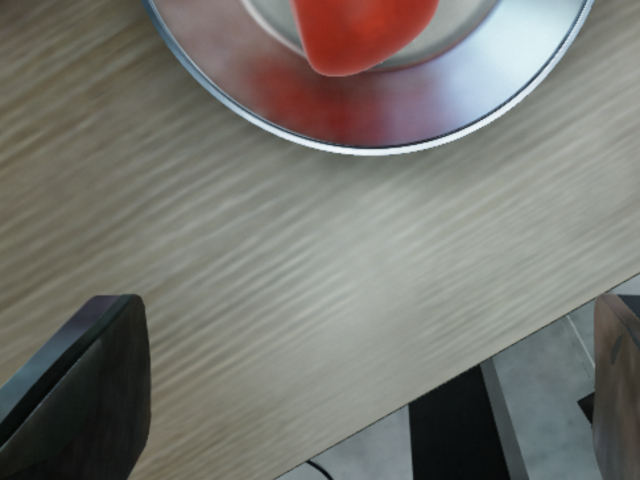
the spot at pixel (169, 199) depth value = 24.8 centimetres
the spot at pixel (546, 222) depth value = 23.8 centimetres
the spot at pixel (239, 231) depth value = 24.9 centimetres
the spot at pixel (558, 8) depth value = 19.6 centimetres
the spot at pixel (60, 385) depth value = 7.8 centimetres
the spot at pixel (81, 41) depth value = 23.2 centimetres
